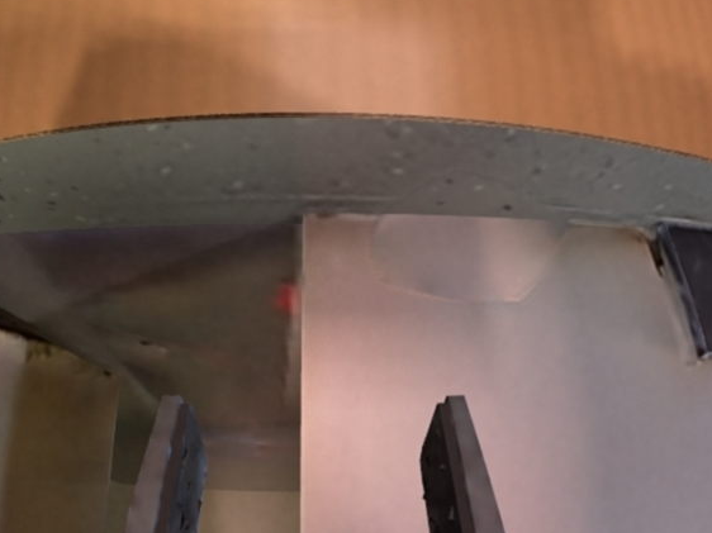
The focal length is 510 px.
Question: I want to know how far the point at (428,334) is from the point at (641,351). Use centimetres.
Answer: 21.8

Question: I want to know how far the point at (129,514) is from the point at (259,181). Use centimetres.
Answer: 38.6

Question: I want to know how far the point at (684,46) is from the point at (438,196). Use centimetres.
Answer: 35.1

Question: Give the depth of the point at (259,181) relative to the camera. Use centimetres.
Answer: 44.0

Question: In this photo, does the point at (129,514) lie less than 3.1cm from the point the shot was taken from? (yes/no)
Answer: no

